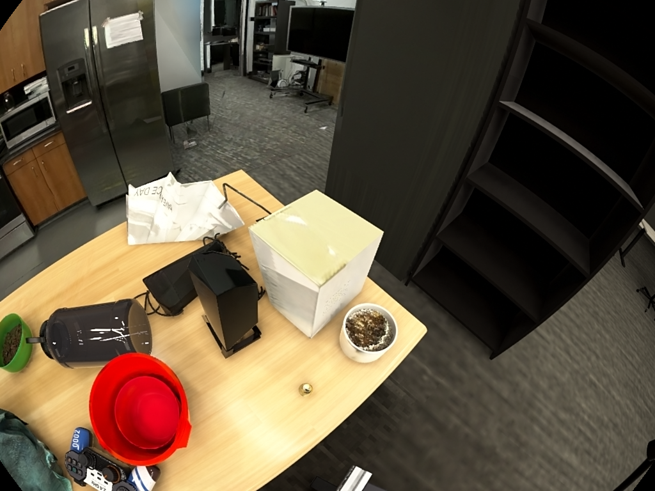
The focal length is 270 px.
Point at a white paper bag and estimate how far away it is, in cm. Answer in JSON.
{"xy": [155, 216], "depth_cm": 48.9}
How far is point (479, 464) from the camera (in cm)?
93.1
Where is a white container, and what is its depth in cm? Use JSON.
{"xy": [367, 333], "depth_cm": 37.4}
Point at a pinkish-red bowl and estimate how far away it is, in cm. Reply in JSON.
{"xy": [144, 398], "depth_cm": 28.4}
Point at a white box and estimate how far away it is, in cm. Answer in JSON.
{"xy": [322, 255], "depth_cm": 32.6}
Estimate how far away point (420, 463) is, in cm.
96.1
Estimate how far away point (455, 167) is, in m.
1.11
